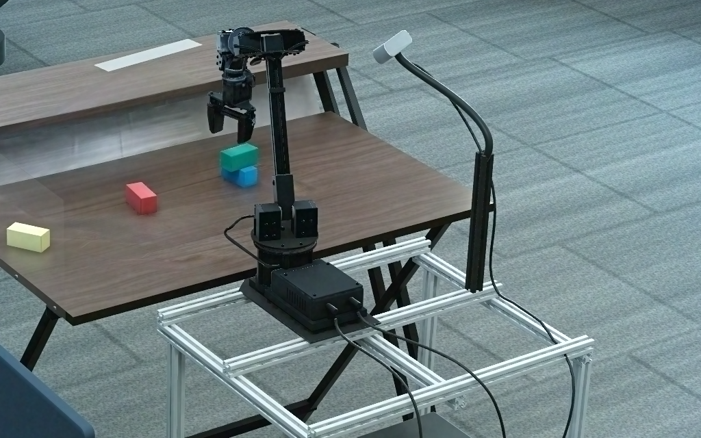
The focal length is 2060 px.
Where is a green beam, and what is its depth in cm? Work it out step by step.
Location: (248, 152)
Endpoints: (219, 163), (257, 151)
Size in pixels = sqrt((257 - 219)^2 + (163 - 151)^2) = 40 px
Actual size: about 6.7 cm
Depth = focal length * actual size / size in pixels = 2060 * 6.7 / 40 = 345.1 cm
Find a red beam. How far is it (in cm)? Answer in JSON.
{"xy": [144, 201], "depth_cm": 331.2}
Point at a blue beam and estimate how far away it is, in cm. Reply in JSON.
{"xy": [245, 174], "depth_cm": 342.7}
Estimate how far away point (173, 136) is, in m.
3.59
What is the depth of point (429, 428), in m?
3.24
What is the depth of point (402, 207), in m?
3.40
